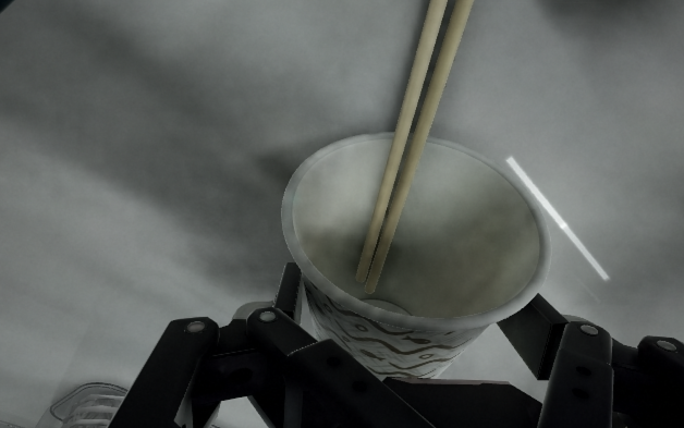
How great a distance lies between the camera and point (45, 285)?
0.731 ft

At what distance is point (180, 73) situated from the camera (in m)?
0.149

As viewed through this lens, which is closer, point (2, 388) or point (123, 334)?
point (123, 334)

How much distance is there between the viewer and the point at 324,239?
177 mm

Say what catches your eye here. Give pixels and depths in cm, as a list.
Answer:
- wooden chopstick [406,172]: 16.6 cm

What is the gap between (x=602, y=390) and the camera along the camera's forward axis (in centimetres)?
8.6

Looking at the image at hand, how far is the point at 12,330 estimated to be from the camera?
24.9 centimetres

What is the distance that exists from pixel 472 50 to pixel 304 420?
132mm

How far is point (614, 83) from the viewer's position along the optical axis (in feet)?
0.503

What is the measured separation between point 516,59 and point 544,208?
77mm

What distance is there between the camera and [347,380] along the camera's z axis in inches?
3.27

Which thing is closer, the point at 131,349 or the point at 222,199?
the point at 222,199

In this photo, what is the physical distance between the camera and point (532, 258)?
130mm

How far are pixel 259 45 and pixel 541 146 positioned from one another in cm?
12.2

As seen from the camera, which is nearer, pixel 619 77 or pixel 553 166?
pixel 619 77

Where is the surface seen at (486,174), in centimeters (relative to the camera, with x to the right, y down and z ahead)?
(5.7, -1.5, 15.7)

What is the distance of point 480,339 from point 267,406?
18.8 cm

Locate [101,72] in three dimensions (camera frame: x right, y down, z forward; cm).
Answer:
(-9.0, -5.3, 14.9)
